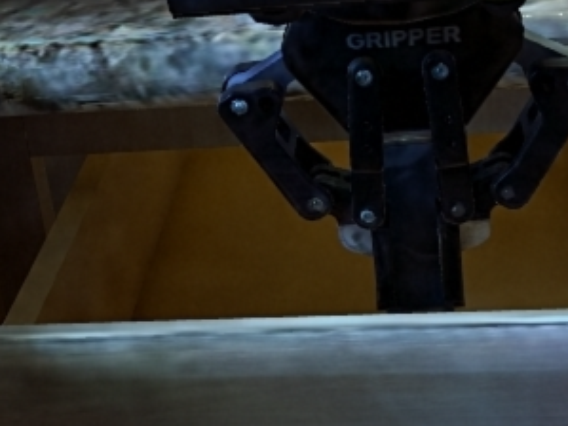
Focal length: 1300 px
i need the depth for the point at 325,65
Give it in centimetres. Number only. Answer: 44.9
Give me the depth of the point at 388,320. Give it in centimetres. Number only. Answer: 44.0
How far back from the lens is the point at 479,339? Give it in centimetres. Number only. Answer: 43.0
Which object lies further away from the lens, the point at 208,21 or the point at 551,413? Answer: point at 208,21
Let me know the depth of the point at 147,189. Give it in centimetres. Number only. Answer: 72.8
